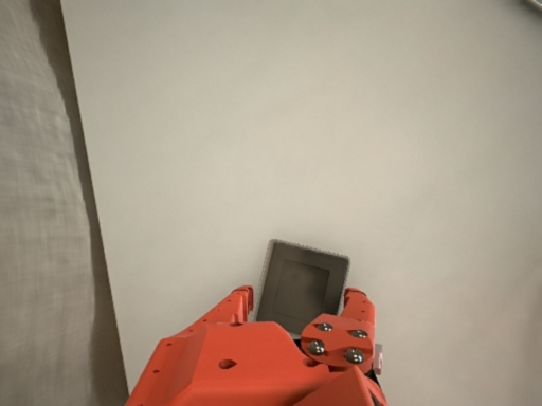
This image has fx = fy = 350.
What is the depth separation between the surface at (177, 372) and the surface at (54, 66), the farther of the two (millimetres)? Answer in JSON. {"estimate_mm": 225}
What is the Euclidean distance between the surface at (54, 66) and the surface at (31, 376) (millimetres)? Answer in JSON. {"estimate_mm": 258}
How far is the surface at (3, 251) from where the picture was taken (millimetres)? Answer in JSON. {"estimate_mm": 208}
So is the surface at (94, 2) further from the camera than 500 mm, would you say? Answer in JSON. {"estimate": false}
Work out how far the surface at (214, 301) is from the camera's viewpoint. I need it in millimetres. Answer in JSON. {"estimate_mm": 246}
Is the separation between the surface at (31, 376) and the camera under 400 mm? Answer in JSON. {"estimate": true}
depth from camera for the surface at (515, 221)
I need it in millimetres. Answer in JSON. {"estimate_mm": 209}
